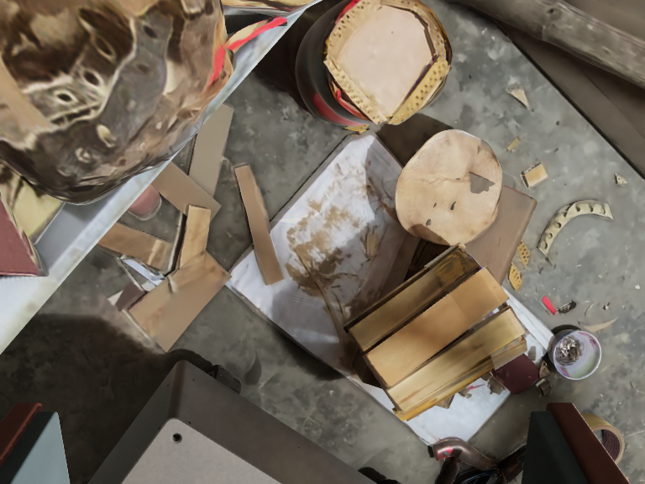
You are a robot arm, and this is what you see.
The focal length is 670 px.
Report the depth value at the cardboard strip at (215,126). (Unit: centimeters) No need to be exact.

107 cm

Report the depth value at the red strip at (234,45). (Unit: centimeters) No need to be exact.

56 cm

Report the depth value at the spot at (317,463). (Unit: centimeters) No need to be exact.

89 cm

Report the depth value at the spot at (118,190). (Unit: centimeters) No need to be exact.

59 cm

Report the depth value at the spot at (327,216). (Unit: centimeters) No need to be exact.

112 cm

Report the depth value at the spot at (416,146). (Unit: centimeters) No need to be exact.

113 cm

